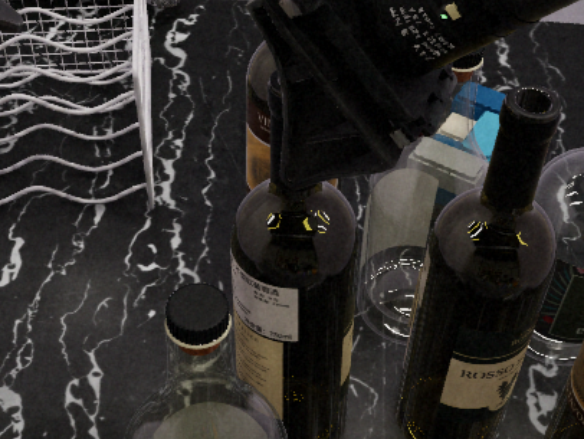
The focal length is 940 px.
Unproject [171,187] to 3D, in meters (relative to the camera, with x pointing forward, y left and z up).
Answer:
(0.835, 0.106, 0.028)

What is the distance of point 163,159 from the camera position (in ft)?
2.821

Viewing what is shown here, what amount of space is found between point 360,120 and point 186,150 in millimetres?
461

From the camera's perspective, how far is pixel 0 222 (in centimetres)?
79.9

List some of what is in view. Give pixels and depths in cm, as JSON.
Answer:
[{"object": "white wire wine rack", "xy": [146, 153], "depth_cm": 76.3}]

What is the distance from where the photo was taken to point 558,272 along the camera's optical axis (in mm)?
645

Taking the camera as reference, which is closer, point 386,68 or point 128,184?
point 386,68

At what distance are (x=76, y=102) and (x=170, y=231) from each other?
19.5cm

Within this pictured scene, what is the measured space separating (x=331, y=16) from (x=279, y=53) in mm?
36

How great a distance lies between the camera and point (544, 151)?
0.483 meters

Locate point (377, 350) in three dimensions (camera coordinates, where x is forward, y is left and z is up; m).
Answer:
(0.720, -0.065, -0.100)

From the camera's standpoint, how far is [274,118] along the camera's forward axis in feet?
1.574

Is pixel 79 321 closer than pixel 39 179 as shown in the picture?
Yes

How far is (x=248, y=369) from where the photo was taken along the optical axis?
0.593m

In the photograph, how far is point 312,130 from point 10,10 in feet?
0.631

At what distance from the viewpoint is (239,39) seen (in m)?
0.992

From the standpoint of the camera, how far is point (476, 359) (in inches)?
22.34

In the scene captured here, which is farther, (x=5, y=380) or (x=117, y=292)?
(x=117, y=292)
